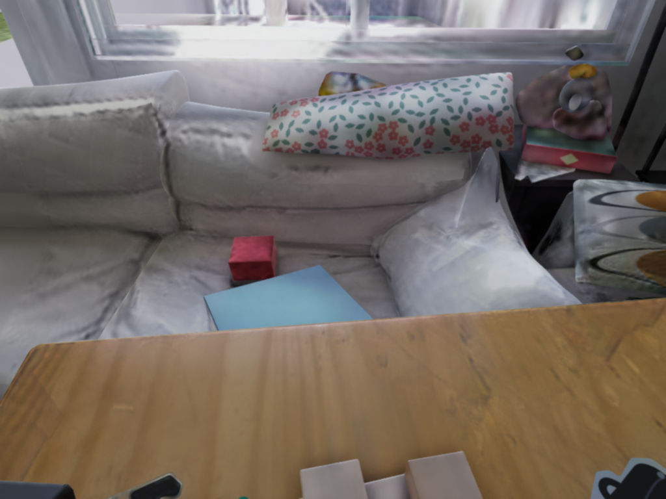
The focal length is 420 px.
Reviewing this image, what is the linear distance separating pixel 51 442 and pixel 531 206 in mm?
1385

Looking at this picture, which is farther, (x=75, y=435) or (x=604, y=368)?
(x=604, y=368)

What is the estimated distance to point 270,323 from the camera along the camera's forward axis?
0.89 m

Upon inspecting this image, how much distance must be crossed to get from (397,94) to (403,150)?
0.17 meters

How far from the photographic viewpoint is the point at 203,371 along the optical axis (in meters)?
0.24

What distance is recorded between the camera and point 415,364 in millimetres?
245

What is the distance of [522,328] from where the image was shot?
267 millimetres

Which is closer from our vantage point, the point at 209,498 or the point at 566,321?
the point at 209,498

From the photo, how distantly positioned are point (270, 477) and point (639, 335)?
23.7 centimetres

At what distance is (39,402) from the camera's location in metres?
0.23

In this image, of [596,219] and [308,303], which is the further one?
[596,219]

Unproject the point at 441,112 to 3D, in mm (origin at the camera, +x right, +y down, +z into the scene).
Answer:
(298, -374, 1143)

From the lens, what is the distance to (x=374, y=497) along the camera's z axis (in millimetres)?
175

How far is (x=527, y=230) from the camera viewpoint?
139.3cm

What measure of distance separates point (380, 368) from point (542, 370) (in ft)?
0.31

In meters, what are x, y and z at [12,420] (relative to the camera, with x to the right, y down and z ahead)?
(-0.166, 0.089, 0.216)

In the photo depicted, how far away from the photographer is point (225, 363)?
24.5cm
